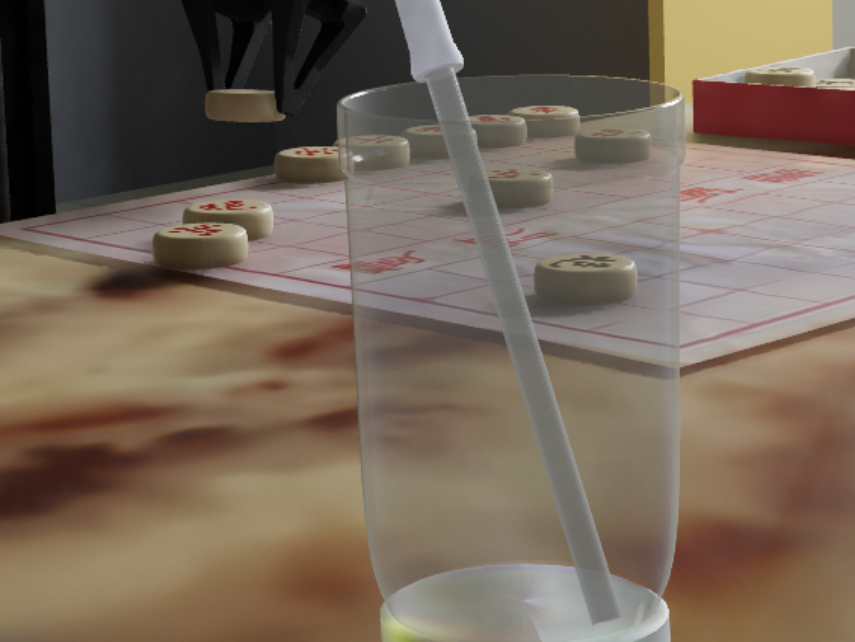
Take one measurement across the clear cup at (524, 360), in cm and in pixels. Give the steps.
Real size ≈ 7.7 cm
Endpoints: (355, 360), (679, 360)
Size in pixels = 679 - 355 = 324 px
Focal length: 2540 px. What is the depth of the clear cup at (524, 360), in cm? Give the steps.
Distance from the camera = focal length × real size / size in pixels = 2540 × 7.7 / 324 = 60.4 cm
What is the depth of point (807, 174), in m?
1.444
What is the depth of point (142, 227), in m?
1.337
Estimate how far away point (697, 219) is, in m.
1.314
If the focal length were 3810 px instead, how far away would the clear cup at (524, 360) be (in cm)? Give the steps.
Distance from the camera = focal length × real size / size in pixels = 3810 × 7.7 / 324 = 90.5 cm
